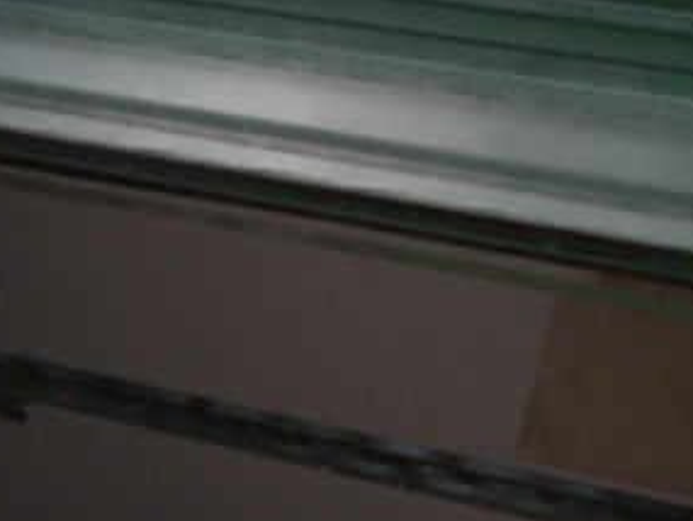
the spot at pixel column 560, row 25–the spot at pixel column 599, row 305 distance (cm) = 54.9
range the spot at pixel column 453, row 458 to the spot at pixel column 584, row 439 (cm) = 10.1
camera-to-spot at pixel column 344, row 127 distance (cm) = 38.6
